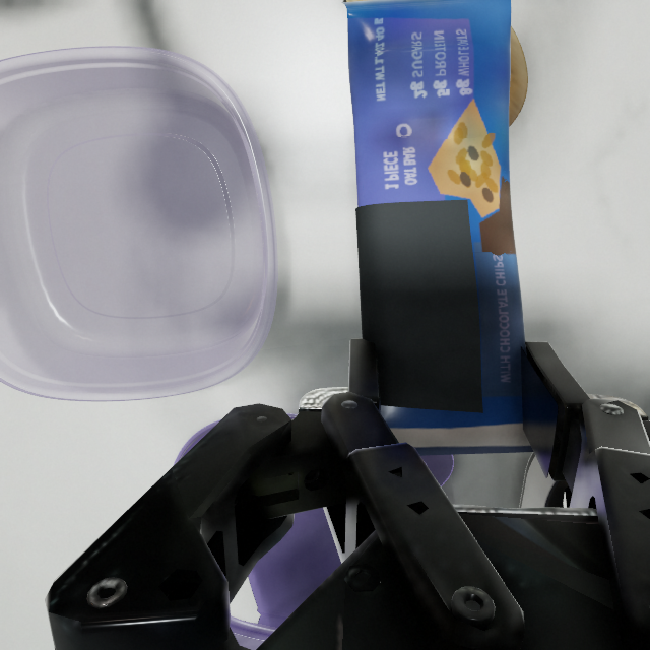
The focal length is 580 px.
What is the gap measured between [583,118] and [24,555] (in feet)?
1.402

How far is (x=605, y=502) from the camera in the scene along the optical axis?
8.9cm

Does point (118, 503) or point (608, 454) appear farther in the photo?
point (118, 503)

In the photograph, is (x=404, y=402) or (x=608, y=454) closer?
(x=608, y=454)

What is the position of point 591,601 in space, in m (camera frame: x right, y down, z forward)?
(0.036, 0.038, 0.079)

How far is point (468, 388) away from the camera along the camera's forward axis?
159mm

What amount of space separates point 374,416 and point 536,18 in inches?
10.42

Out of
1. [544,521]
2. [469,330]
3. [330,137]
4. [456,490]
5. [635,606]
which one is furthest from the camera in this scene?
[456,490]

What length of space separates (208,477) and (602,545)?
0.064 metres

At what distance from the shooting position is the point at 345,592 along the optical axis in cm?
8.0

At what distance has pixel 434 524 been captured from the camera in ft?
0.274

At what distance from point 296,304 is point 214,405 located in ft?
0.263

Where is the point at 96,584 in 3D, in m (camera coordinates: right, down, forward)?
(-0.031, 0.035, 0.078)

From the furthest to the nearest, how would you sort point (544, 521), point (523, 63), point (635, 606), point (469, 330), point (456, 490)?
point (456, 490)
point (523, 63)
point (469, 330)
point (544, 521)
point (635, 606)

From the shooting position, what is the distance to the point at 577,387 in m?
0.138

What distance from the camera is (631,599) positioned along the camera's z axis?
7.2cm

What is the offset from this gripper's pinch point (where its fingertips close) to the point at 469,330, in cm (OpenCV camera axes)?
(0.5, -1.1, -1.2)

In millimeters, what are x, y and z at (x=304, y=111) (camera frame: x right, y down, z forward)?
(-11, -114, 309)

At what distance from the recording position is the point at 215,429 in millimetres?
115

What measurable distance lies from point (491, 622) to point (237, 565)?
2.14 inches

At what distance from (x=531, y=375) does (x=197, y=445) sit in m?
0.088

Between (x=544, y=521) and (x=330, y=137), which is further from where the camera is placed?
(x=330, y=137)

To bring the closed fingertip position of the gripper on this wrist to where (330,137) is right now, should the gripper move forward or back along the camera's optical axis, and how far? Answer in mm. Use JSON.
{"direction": "forward", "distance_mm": 141}

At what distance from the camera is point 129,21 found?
0.304m

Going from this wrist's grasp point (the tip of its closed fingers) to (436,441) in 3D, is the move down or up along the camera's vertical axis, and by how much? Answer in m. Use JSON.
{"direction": "down", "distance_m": 0.019}

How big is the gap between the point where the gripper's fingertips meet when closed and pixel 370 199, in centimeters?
5.3

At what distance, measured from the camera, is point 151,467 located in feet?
1.181
